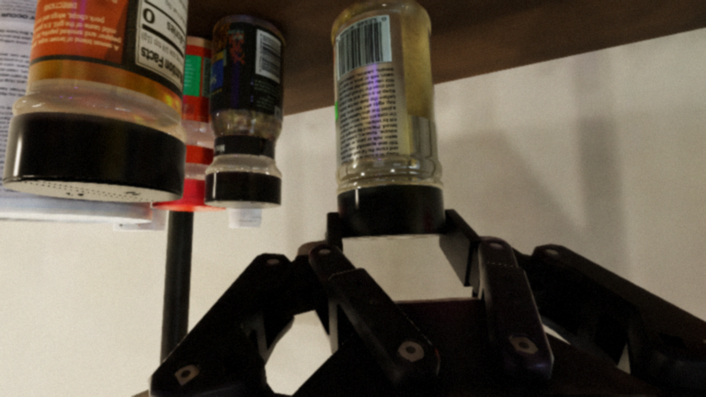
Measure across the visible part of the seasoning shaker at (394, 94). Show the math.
Physical size ≈ 5.0 cm
Opposite edges: (334, 98), (434, 92)
Size in pixels = √((434 − 334)² + (98 − 92)²) = 100 px
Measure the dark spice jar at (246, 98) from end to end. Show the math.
Physical size ≈ 10.9 cm
Opposite edges: (243, 171), (251, 15)
Size in pixels = √((251 − 243)² + (171 − 15)²) = 156 px
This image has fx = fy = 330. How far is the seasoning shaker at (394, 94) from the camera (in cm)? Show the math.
Depth = focal length × physical size ÷ size in pixels = 330 × 5.0 ÷ 100 = 16.5 cm
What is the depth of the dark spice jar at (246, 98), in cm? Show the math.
Depth = focal length × physical size ÷ size in pixels = 330 × 10.9 ÷ 156 = 23.1 cm
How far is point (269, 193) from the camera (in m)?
0.22
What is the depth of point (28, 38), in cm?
17.4
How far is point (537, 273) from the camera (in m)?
0.12
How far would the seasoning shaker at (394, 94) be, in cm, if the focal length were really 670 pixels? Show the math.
Depth = focal length × physical size ÷ size in pixels = 670 × 5.0 ÷ 100 = 33.5 cm
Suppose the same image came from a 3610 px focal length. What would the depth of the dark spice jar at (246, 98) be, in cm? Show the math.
Depth = focal length × physical size ÷ size in pixels = 3610 × 10.9 ÷ 156 = 252.2 cm
